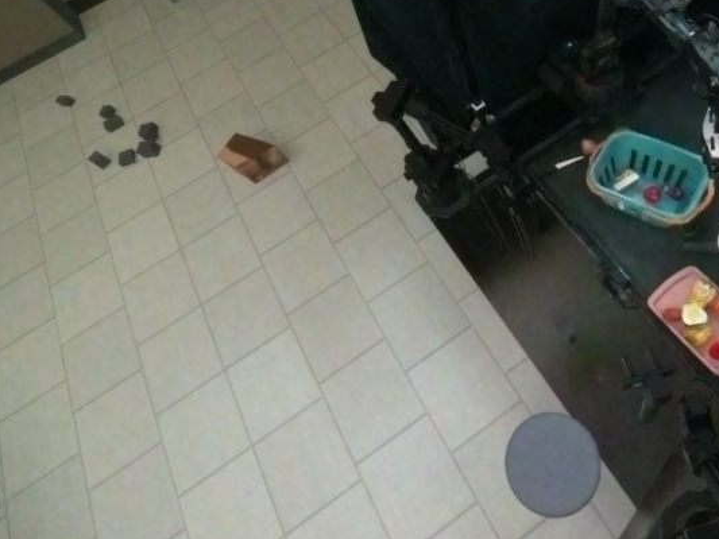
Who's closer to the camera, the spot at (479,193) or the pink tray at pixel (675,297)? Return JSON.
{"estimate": "pink tray at pixel (675,297)"}
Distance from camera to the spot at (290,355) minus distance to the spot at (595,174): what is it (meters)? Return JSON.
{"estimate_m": 1.16}
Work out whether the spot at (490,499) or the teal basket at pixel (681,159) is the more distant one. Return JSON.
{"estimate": "spot at (490,499)"}
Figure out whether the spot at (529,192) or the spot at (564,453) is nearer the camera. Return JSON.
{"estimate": "spot at (529,192)"}
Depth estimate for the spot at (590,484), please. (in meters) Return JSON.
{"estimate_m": 1.21}
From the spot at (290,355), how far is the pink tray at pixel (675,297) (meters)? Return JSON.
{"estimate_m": 1.58}
